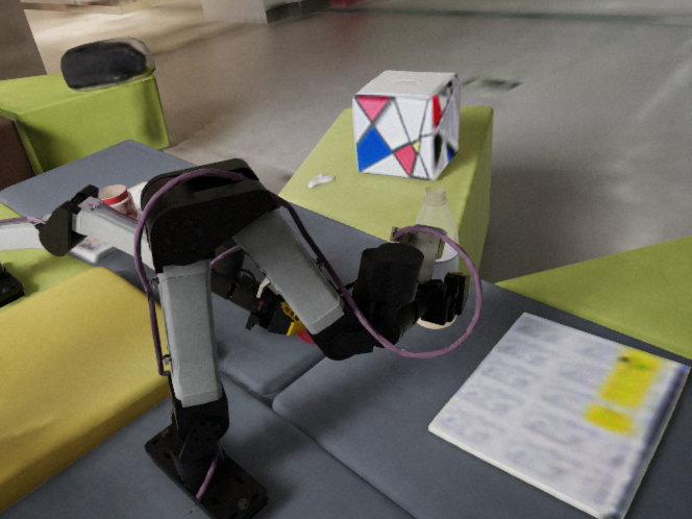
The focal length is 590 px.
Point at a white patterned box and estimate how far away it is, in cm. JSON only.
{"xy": [401, 140], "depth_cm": 142.6}
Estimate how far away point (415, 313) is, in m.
0.778
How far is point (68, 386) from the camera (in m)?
0.951
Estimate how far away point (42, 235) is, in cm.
110.1
